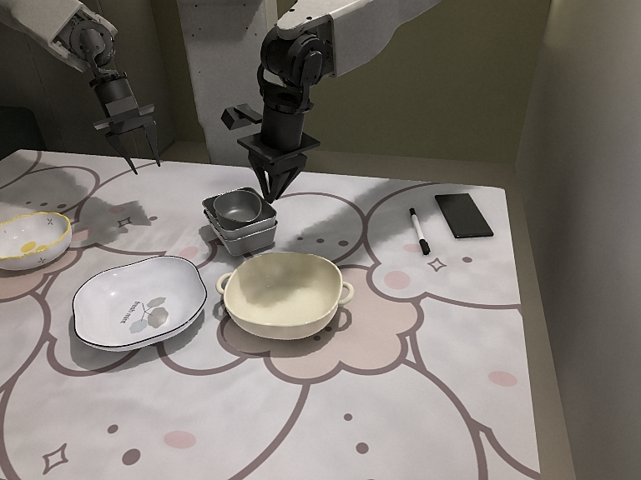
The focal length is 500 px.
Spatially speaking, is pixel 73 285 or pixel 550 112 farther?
pixel 550 112

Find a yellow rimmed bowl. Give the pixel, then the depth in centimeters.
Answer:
[34, 248], 90.6 centimeters

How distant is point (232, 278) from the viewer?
749 millimetres

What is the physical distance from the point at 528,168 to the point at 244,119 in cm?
193.4

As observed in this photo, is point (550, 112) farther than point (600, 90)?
Yes

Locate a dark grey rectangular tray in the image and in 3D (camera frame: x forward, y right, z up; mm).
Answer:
[244,247], at (864, -131, -14)

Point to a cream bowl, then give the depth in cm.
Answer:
(296, 307), 75.7 cm

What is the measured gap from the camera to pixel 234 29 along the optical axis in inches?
41.29

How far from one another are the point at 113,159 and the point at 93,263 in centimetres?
43.5

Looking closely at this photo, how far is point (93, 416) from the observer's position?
61.2cm

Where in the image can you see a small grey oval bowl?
[233, 206]

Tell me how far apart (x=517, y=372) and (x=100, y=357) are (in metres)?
0.563

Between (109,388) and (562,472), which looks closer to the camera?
(109,388)

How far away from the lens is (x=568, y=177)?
163.7 cm

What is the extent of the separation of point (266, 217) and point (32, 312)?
0.405 metres

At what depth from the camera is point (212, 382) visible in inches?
25.57

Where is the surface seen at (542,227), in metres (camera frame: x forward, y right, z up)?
(1.920, 0.859, 0.047)

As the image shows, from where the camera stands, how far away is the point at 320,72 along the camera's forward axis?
2.097ft

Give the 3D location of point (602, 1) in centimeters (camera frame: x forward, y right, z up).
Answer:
(148.2, 84.0, 71.3)

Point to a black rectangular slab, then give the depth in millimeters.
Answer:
(471, 220), 930 millimeters

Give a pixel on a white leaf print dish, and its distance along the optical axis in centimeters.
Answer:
(151, 304), 77.2 centimeters

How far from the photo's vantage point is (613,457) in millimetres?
1065

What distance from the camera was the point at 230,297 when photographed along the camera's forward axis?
736 mm
